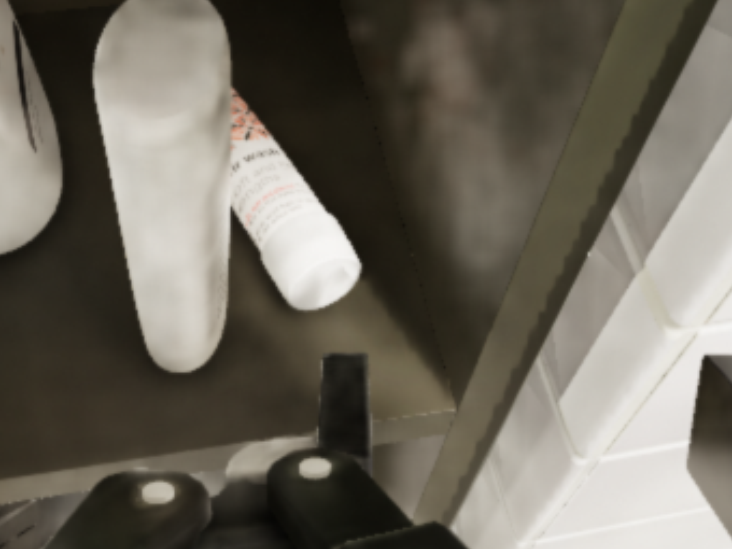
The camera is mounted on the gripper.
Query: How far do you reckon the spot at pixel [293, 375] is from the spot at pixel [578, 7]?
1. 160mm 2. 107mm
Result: 1
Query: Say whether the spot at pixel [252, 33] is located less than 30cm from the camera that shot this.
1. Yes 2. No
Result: 2
